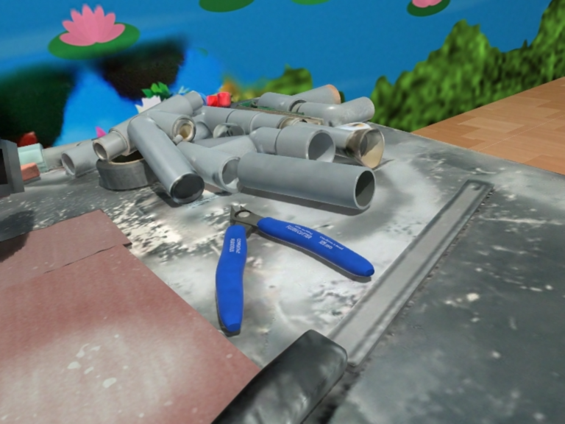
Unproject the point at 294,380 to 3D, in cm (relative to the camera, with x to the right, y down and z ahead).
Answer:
(0.4, 5.7, 16.4)

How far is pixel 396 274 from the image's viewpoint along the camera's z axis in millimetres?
224

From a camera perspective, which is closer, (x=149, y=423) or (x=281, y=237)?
(x=149, y=423)

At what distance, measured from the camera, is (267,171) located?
1.067ft

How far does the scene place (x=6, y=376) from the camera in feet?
0.662

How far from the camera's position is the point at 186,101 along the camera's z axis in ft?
1.487

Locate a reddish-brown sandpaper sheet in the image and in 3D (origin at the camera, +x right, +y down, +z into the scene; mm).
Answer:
[29,264], at (-155, 32, 295)

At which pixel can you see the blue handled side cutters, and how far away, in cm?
(327, 246), 24.4 cm

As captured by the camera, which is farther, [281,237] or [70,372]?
[281,237]

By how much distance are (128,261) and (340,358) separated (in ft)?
0.503

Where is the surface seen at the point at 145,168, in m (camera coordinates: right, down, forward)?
(-0.111, -0.035, 0.391)

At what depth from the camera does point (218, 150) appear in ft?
1.227

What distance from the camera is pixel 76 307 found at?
24.2 centimetres

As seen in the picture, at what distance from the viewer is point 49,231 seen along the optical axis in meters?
0.336

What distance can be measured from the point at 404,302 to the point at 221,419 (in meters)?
0.093

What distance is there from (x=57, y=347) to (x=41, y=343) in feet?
0.034

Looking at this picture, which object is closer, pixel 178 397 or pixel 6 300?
pixel 178 397

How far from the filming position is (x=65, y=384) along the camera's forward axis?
19.2 centimetres
